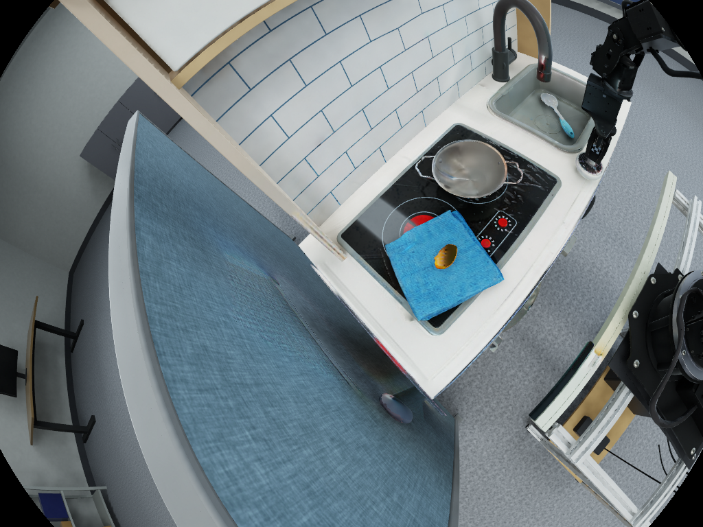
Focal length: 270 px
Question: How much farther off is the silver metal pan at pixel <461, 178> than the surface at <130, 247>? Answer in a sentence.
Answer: Depth difference is 169 mm.

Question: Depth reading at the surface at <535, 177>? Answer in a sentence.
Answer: That's 303 mm.

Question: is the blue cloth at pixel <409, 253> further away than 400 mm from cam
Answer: No

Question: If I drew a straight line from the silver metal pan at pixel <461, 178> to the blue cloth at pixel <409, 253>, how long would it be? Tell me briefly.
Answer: About 132 mm.

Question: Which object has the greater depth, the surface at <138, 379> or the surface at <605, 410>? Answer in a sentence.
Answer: The surface at <605, 410> is the farther one.

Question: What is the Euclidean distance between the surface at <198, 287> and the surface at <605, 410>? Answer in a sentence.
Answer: That's roughly 470 mm.

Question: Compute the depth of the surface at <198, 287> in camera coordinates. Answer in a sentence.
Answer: It's roughly 236 mm from the lens.

